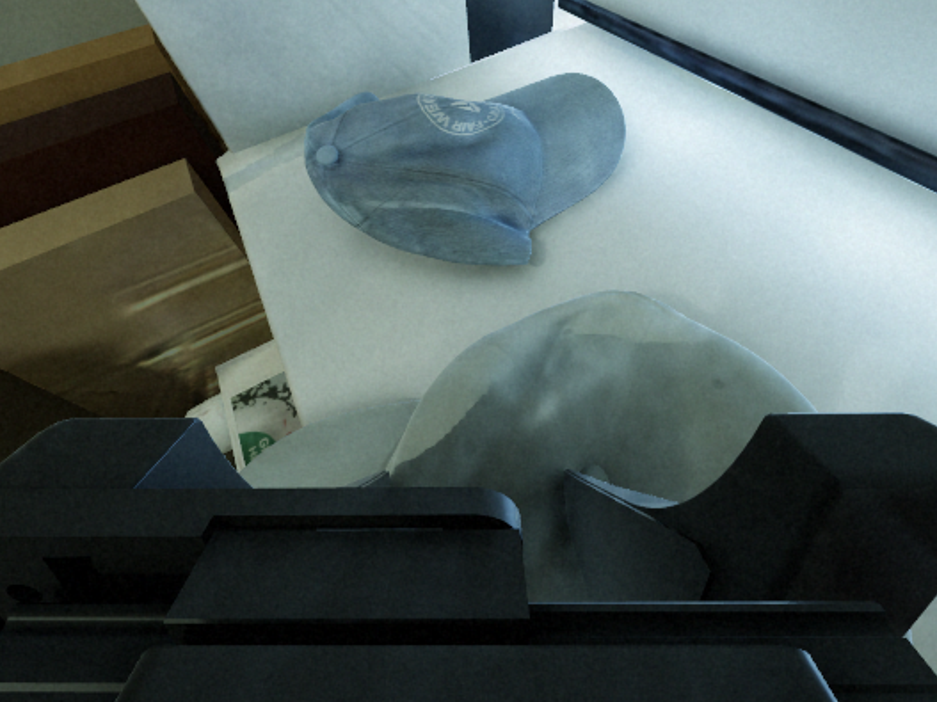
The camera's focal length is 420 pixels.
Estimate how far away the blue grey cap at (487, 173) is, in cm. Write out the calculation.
Actual span ≈ 22.4 cm
Endpoints: (316, 189), (618, 162)
Span in the image = √((618 - 316)² + (189 - 162)²) = 303 px
Distance from the camera = focal length · actual span / span in the image = 420 · 22.4 / 303 = 31.0 cm
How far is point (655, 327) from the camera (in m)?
0.18
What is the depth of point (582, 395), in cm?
15.8
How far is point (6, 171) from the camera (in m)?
0.61
